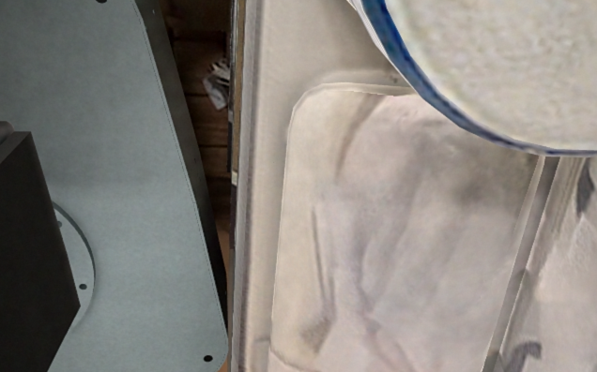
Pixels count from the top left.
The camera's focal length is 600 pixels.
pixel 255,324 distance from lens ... 27.2 cm
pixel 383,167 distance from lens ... 20.7 cm
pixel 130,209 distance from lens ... 67.6 cm
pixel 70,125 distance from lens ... 62.2 cm
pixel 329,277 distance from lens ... 23.0 cm
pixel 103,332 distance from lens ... 75.3 cm
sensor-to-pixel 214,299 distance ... 74.9 cm
